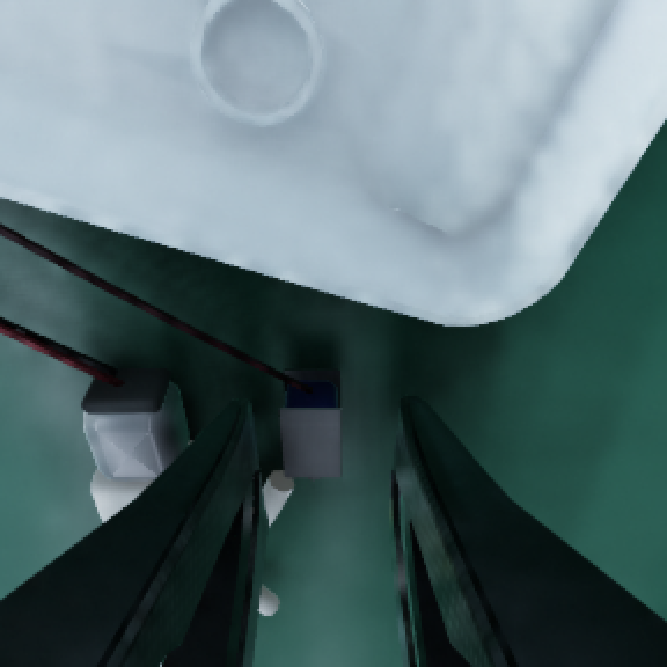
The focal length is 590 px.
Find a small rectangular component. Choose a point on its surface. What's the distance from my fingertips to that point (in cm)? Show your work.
Where the fingertips would meet: pixel (322, 430), depth ≈ 10.1 cm
Small rectangular component: pixel (299, 429), depth ≈ 9.5 cm
Ahead = object depth - fingertip depth = 9.5 - 10.1 = -0.6 cm
Right of the fingertips ≈ -0.4 cm
Down from the fingertips ≈ -0.1 cm
Straight-line distance = √(ahead² + right² + down²) = √((-0.6)² + (-0.4)² + (-0.1)²) = 0.7 cm
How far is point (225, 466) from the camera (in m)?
0.075
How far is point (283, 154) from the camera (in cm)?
7.6
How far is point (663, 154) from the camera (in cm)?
8.1
